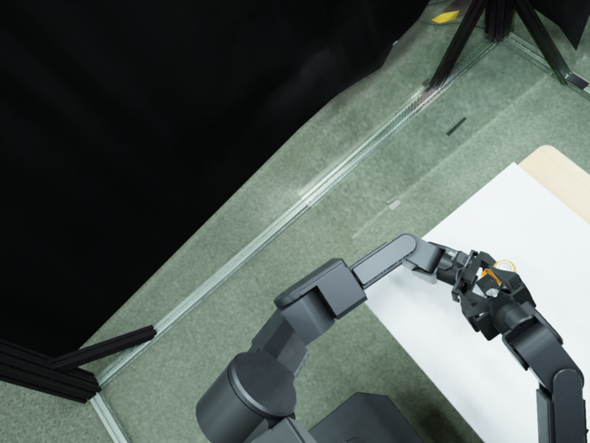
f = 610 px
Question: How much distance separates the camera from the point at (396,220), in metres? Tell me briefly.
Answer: It's roughly 2.20 m from the lens.

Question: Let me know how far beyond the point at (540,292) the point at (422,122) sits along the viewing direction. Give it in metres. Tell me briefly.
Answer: My estimate is 1.02 m.

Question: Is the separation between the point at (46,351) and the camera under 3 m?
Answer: yes

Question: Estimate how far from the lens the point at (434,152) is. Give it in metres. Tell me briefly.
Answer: Around 2.28 m.

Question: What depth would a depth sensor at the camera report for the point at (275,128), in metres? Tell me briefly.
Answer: Its depth is about 2.33 m.

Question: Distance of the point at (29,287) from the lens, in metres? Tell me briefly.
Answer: It's about 1.88 m away.

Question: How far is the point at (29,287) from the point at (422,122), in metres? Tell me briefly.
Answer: The distance is about 1.50 m.

